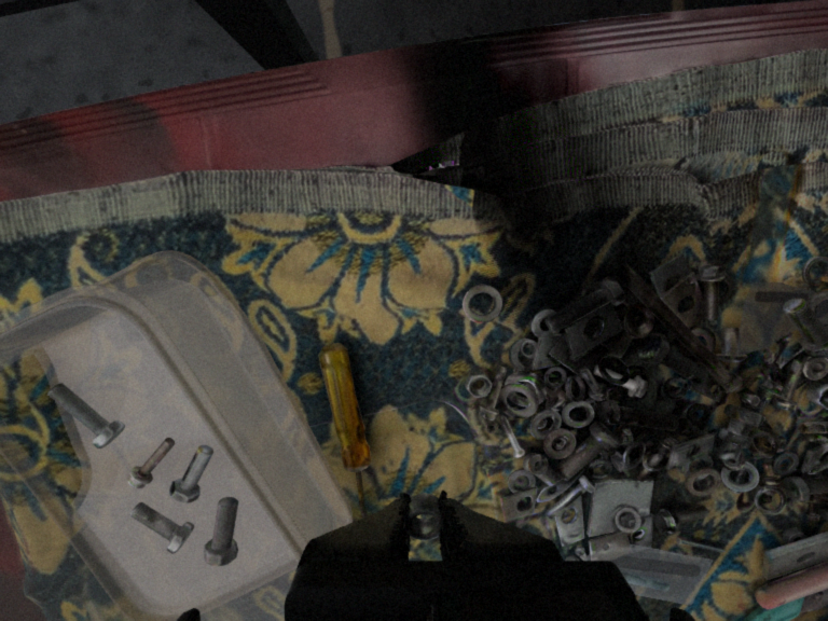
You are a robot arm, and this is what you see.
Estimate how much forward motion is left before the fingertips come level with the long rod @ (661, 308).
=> ~11.0 centimeters
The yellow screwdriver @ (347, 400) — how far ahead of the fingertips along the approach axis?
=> ~10.3 centimeters
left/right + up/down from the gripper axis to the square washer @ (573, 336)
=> right by 9.2 centimeters; up by 4.9 centimeters
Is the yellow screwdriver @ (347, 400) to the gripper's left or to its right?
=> left
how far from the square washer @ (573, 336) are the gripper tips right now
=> ~15.2 centimeters
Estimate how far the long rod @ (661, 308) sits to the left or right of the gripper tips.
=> right by 14.4 centimeters
